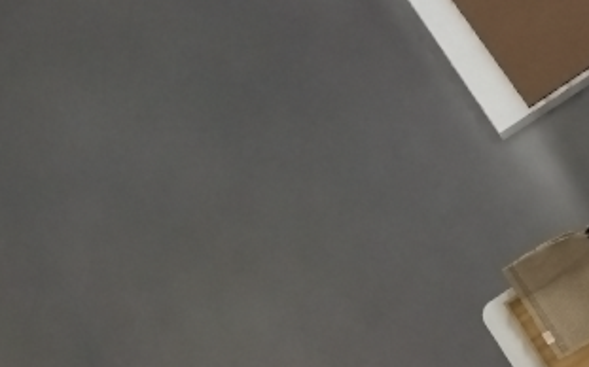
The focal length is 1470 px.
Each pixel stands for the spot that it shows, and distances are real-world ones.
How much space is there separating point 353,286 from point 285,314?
228mm

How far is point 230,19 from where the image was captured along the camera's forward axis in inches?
186.24

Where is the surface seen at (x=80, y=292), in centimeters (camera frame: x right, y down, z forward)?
(-68.2, 34.7, 466.1)

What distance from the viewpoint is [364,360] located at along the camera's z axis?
436.8cm

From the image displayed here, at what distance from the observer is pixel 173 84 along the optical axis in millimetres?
4734

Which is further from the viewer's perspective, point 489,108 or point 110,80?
point 110,80

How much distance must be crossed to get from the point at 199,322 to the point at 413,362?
68.5cm

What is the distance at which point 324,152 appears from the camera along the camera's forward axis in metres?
4.55

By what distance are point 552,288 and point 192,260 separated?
1453mm

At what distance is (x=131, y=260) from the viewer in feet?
15.22

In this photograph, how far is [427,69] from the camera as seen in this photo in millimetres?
4518

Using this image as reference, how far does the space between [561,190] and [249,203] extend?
961 mm

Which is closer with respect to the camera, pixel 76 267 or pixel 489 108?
pixel 489 108

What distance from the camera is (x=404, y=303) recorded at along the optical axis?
4374 millimetres

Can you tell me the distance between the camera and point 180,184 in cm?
465.1

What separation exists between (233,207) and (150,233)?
0.28 metres

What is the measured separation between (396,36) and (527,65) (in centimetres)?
45.3

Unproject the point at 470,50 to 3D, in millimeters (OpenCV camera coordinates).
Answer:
(525, -397, 4398)

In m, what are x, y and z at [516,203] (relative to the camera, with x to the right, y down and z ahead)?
(0.656, 0.059, 4.352)

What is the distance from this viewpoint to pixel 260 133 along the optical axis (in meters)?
4.62

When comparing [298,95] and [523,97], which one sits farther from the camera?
[298,95]
